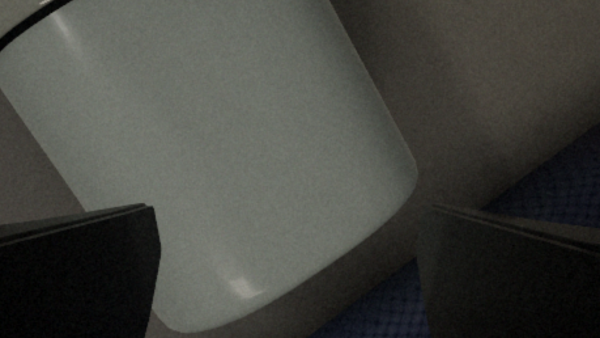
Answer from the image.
Please give distance of the spot at pixel (394,1) from the spot at pixel (364,288). (in mm) Reply in plain English. From the spot at pixel (394,1) to the spot at pixel (364,288) it is 147 millimetres.
Estimate the camera's range to the spot at pixel (364,288). (in mm) Reply in plain English. The spot at pixel (364,288) appears at a camera distance of 370 millimetres.
Is the spot at pixel (76,51) less than 300 millimetres from the camera? Yep.
From where this photo was taken, how far away is the spot at pixel (596,177) (mm)? Reply in plain English. Along the camera's viewing axis, the spot at pixel (596,177) is 335 millimetres out.
